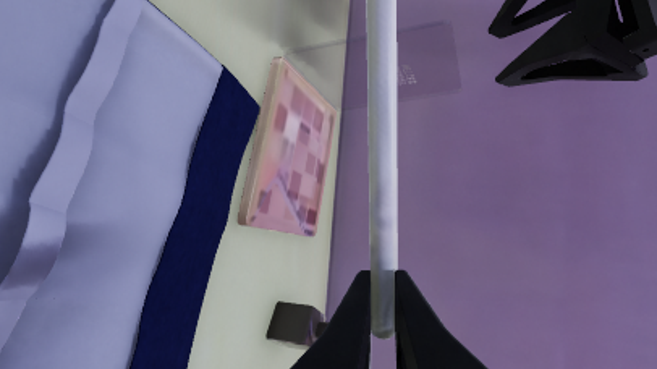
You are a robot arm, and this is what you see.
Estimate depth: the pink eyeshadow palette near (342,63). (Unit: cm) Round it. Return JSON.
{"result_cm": 28}

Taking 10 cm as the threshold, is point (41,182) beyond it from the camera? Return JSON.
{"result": true}

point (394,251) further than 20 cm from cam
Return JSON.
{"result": false}

